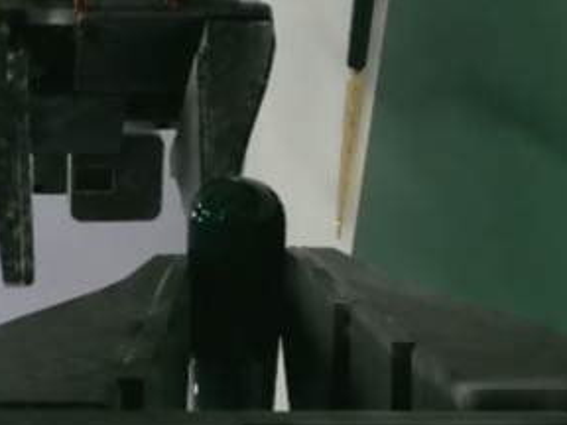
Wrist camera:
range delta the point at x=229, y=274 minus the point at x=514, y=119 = -0.215 m
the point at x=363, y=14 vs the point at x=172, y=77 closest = the point at x=172, y=77
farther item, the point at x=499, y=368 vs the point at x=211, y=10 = the point at x=211, y=10
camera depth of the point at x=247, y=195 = 0.132 m
